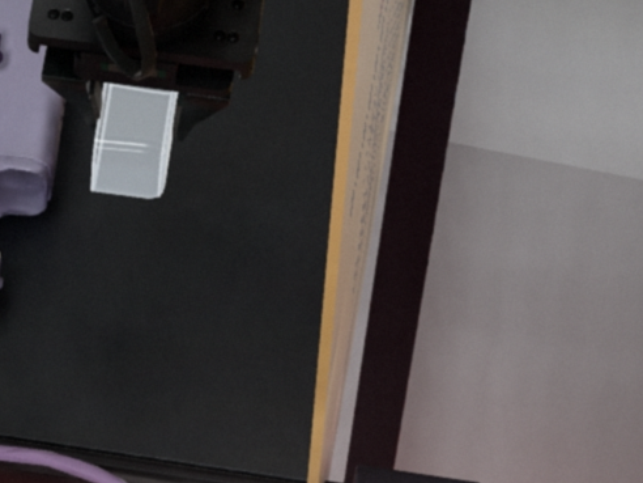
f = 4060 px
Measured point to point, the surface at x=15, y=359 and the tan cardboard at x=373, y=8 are 0.35 metres apart.
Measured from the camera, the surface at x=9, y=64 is 1.96 metres away.
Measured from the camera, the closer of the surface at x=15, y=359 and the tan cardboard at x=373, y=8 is the tan cardboard at x=373, y=8.
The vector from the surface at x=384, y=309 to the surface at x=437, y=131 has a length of 0.18 metres.
